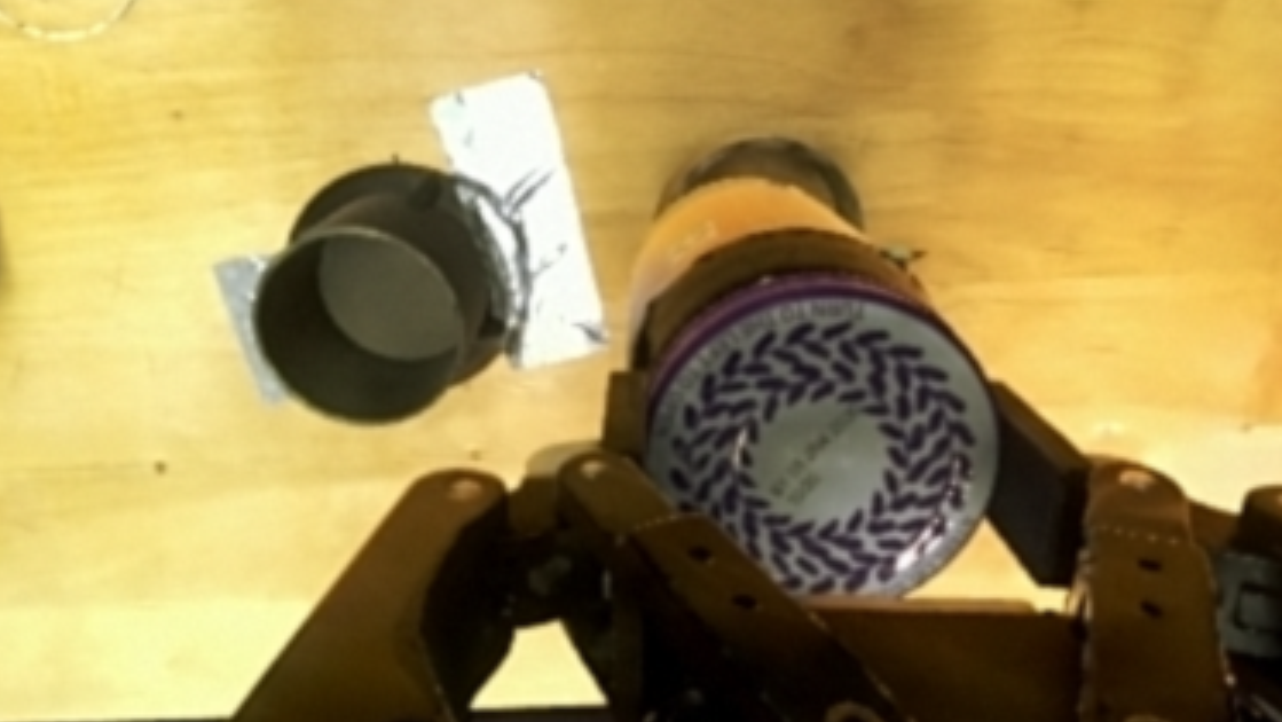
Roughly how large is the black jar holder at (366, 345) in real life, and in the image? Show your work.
Physical size ≈ 9.1 cm
Edges: (254, 342), (480, 257)
Apparent size = sqrt((480 - 254)^2 + (342 - 257)^2) = 241 px
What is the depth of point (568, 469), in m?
0.118
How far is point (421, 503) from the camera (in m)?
0.109
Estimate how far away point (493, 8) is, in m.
0.335
